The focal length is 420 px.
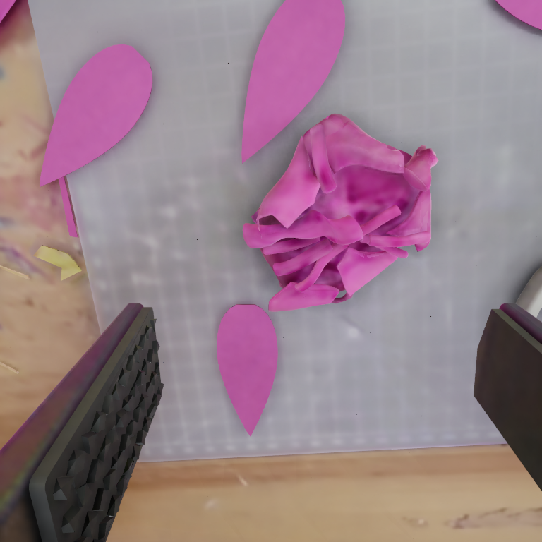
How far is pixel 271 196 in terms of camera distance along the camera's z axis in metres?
0.128

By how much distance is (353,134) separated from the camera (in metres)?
0.131

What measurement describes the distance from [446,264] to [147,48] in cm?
14.1

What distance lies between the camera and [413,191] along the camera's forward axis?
0.438 ft

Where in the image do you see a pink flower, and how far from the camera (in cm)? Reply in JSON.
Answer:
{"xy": [329, 207], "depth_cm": 13.6}

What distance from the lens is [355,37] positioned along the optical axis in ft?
0.487

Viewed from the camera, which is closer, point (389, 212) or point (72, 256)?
point (389, 212)

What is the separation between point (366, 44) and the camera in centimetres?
14.9

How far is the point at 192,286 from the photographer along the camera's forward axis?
0.580 feet

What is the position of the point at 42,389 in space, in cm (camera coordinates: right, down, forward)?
(-10.7, 5.6, 19.6)

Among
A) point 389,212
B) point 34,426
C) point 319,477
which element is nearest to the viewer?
point 34,426

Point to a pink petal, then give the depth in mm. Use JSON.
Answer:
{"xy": [252, 357], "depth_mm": 181}

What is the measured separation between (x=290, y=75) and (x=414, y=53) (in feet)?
0.147

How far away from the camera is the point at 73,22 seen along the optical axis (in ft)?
0.495

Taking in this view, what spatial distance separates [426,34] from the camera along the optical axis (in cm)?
14.7

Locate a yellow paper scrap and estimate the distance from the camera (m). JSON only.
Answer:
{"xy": [49, 254], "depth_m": 0.175}

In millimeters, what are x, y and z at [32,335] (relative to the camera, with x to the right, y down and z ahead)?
(-108, 29, 189)

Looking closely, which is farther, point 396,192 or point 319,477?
point 319,477

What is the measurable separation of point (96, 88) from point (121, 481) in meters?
0.136

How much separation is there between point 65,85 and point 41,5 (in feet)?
0.087
